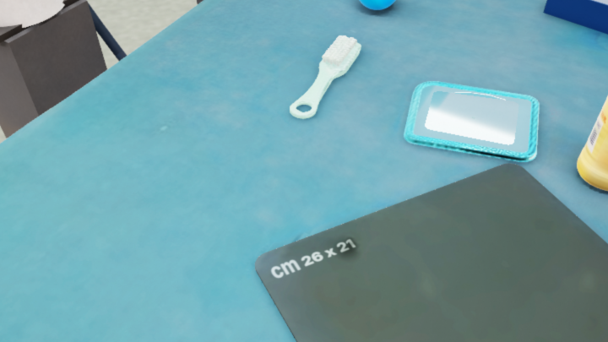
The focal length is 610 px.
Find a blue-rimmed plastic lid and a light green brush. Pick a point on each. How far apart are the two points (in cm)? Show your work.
Blue-rimmed plastic lid: pixel (436, 113), depth ≈ 67.6 cm
Light green brush: pixel (337, 59), depth ≈ 73.5 cm
Difference in the image plane ≈ 13.2 cm
Depth difference = 73.5 - 67.6 = 5.9 cm
Distance = √(difference in the image plane² + depth difference²) = √(13.2² + 5.9²) = 14.5 cm
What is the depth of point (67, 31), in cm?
88.4
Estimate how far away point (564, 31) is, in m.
0.793
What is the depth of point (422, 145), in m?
0.650
